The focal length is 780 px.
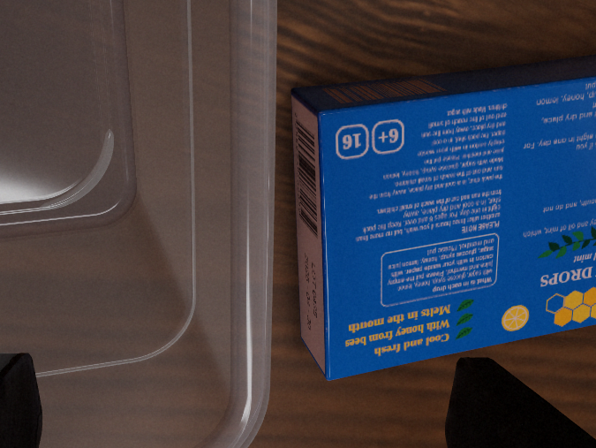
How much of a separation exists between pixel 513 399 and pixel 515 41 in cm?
16.4

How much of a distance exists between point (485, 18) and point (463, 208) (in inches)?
2.24

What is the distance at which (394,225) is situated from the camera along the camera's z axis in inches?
8.45

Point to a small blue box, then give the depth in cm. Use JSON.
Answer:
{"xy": [422, 181], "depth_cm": 21.2}

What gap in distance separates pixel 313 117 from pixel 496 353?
0.127 meters

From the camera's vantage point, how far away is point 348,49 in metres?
0.218

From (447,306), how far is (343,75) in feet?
0.243

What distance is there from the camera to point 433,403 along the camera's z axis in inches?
11.01

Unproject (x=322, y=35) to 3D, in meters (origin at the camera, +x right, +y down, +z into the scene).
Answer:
(0.007, -0.052, 0.214)

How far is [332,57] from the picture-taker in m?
0.217

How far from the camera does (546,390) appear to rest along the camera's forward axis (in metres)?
0.294

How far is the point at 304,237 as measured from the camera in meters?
0.226

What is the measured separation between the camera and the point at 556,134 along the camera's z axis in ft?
0.721

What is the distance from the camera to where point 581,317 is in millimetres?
249

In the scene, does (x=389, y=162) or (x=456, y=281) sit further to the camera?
(x=456, y=281)

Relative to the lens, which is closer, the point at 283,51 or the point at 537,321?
the point at 283,51

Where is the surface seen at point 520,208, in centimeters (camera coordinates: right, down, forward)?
(6.4, -0.5, 22.5)
